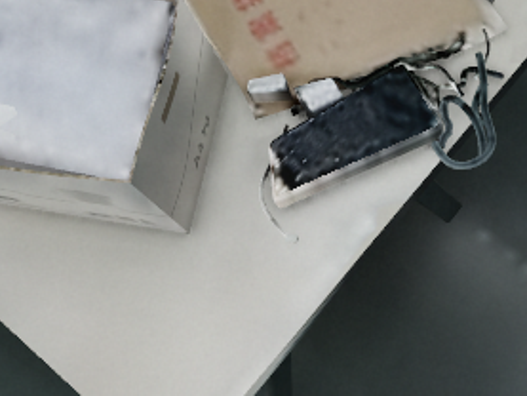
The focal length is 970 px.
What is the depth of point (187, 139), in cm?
119.0
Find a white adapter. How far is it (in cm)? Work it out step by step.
Pixel: (322, 90)
Edge pixels: (300, 103), (336, 85)
Span in the image = √((336 − 300)² + (103 − 85)²) = 40 px
True span ≈ 5.2 cm
Distance from the camera = focal length × true span ÷ span in the image = 970 × 5.2 ÷ 40 = 126.1 cm
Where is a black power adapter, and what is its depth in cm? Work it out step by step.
Pixel: (362, 120)
Edge pixels: (270, 175), (426, 98)
Span in the image = √((426 − 270)² + (175 − 98)²) = 174 px
True span ≈ 22.1 cm
Distance from the camera = focal length × true span ÷ span in the image = 970 × 22.1 ÷ 174 = 123.2 cm
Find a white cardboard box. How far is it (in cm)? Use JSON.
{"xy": [174, 164], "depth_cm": 115.9}
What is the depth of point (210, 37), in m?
1.343
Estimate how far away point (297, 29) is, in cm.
133.0
